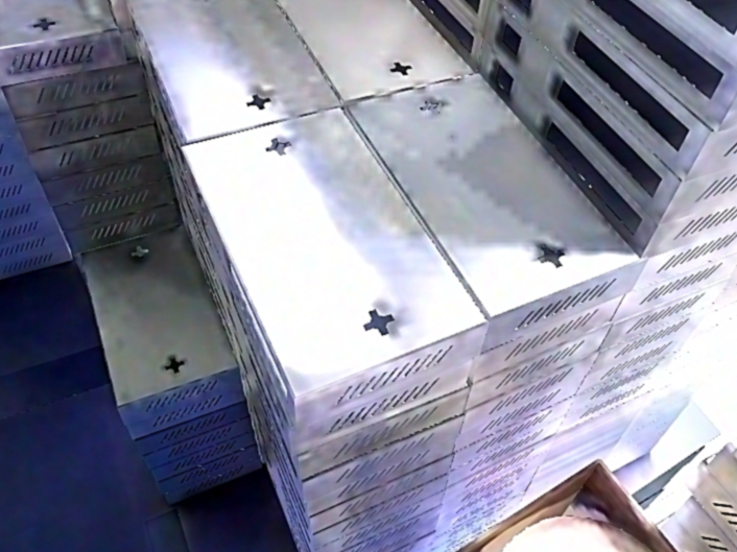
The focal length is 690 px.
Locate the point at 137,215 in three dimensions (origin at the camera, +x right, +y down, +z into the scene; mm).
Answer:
(-199, -53, 604)

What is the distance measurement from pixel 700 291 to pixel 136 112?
419 millimetres

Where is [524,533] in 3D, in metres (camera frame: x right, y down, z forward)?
(0.096, 0.158, 0.425)

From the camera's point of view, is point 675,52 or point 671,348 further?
point 671,348

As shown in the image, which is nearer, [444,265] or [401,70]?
[444,265]

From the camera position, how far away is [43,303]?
81.6cm

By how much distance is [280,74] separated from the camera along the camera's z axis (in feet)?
1.364

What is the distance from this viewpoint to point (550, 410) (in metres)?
0.446

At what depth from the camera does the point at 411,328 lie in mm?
302

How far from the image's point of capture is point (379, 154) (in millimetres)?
372

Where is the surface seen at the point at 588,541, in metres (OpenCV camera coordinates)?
(0.135, 0.162, 0.424)

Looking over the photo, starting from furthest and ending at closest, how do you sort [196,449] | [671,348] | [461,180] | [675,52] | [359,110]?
[196,449], [671,348], [359,110], [461,180], [675,52]

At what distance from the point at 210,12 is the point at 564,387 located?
1.089 feet

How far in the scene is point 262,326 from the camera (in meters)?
0.300

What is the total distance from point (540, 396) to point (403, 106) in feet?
0.620

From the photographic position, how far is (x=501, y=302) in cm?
31.3

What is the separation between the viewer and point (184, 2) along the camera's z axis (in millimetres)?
458

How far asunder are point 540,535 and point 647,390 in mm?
158

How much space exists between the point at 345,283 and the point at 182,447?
0.355 metres

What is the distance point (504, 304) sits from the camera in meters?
0.312

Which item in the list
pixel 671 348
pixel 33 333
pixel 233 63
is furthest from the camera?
pixel 33 333

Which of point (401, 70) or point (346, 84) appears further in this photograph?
point (401, 70)

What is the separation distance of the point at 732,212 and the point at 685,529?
0.188m
